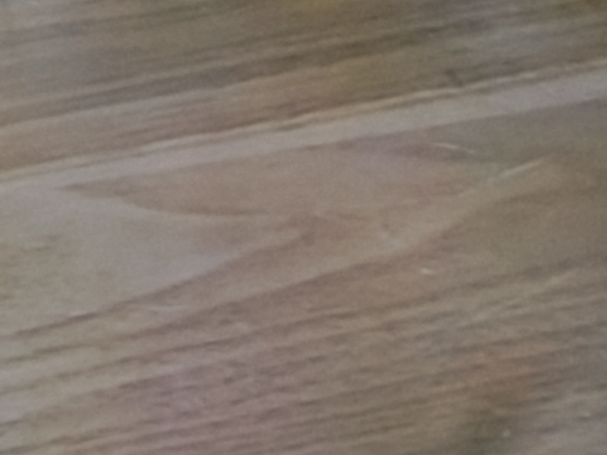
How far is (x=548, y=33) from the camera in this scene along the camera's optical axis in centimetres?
36.2

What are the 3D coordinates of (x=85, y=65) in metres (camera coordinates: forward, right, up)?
(0.350, -0.050, 0.037)

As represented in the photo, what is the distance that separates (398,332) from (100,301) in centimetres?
6.3

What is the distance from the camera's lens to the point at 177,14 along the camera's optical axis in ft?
1.178

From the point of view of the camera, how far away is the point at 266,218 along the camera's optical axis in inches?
13.03

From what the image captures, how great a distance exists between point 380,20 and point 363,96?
2.3 centimetres

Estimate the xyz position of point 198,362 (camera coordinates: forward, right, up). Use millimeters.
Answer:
(311, -22, -28)

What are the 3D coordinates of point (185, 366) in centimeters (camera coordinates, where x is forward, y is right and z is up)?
(31.1, -2.4, -2.9)

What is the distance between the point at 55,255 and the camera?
1.059 ft

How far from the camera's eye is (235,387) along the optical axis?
309 millimetres

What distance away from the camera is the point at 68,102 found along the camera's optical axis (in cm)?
34.4

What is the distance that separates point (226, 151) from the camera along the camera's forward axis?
339 millimetres

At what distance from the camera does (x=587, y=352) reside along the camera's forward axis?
1.045 feet

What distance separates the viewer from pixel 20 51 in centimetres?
35.1

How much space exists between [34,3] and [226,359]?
0.105 m
